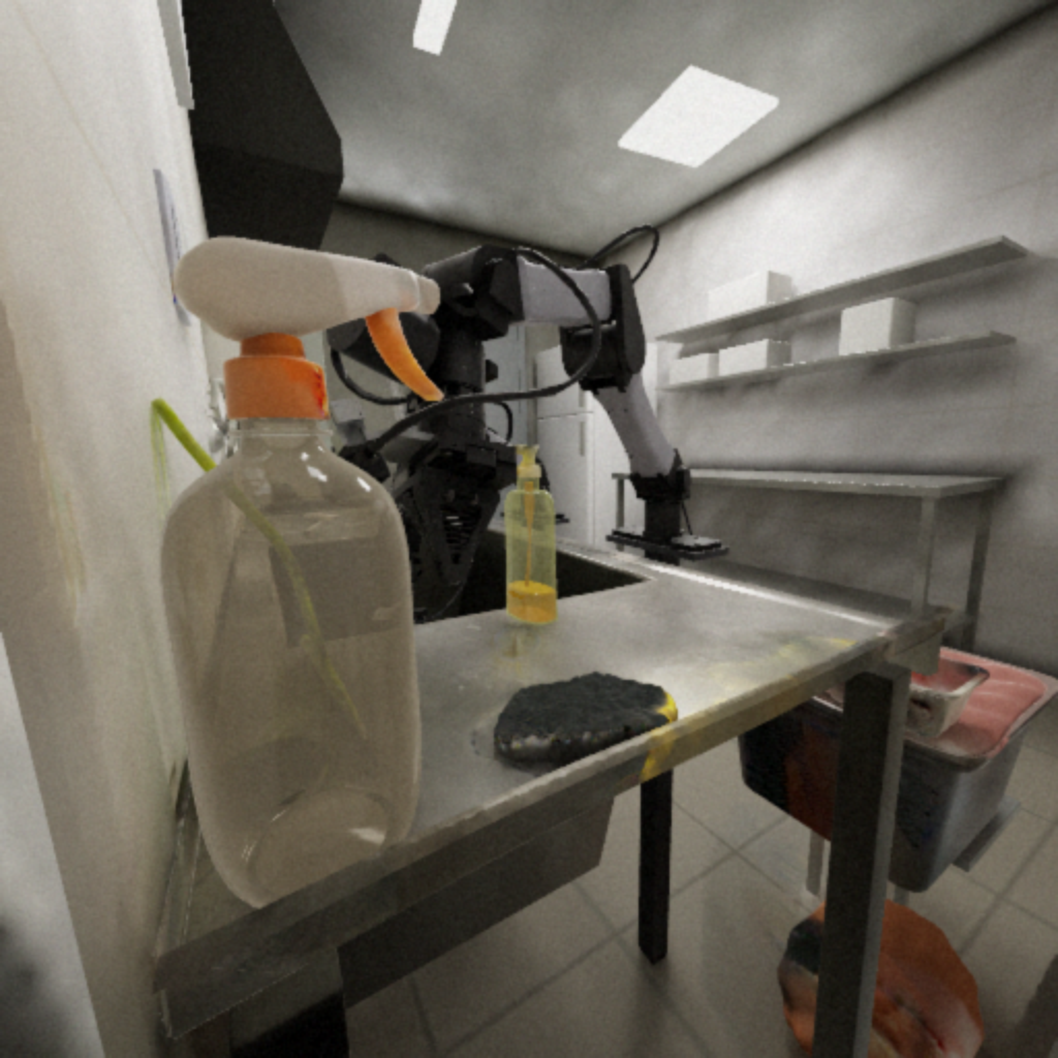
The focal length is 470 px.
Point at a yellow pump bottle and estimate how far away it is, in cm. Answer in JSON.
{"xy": [525, 540], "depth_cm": 45.9}
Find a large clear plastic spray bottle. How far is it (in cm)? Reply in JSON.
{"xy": [277, 519], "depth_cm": 14.9}
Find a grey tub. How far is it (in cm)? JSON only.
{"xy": [922, 848], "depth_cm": 60.1}
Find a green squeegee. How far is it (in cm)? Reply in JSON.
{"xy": [207, 459], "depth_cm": 25.6}
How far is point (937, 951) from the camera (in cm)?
83.0
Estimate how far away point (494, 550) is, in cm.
102.6
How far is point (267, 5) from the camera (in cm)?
134.5
